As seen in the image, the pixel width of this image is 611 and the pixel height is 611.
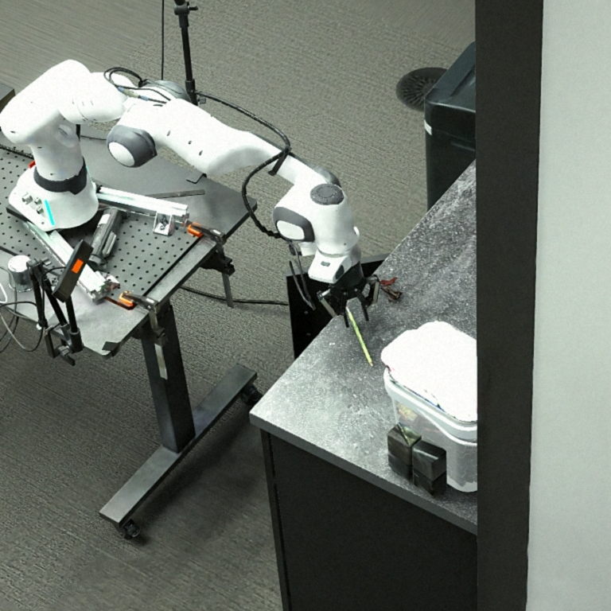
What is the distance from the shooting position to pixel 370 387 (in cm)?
419.6

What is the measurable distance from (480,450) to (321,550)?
91.4 centimetres

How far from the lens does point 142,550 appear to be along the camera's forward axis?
5.011 meters

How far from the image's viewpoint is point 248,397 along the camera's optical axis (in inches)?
207.83

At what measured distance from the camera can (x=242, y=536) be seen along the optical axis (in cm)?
502.1

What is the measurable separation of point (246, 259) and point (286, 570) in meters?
1.371

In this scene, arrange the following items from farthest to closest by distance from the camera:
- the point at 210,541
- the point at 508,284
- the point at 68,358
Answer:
the point at 210,541
the point at 68,358
the point at 508,284

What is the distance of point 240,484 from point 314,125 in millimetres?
1429

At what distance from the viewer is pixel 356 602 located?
4.467m

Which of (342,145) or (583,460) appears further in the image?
(342,145)

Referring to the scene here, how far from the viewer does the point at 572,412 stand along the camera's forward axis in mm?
3355

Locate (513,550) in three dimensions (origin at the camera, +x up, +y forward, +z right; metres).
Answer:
(-0.470, 3.740, 0.398)

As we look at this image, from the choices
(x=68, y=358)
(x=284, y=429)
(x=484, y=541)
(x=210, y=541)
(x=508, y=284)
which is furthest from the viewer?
(x=210, y=541)

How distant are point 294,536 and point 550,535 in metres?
0.936

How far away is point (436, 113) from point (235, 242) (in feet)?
2.509

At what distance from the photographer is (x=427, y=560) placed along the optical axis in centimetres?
416.3

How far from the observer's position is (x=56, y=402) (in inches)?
211.76

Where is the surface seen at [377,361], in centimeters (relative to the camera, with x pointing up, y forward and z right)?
(-12.2, 424.5, 15.6)

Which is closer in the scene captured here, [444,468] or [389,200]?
[444,468]

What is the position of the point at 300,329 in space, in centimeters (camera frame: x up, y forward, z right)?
(-5.7, 463.1, -1.2)

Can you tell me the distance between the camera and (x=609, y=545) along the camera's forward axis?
11.638ft

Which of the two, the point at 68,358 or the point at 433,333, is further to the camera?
the point at 68,358

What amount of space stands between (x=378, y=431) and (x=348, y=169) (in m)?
1.964
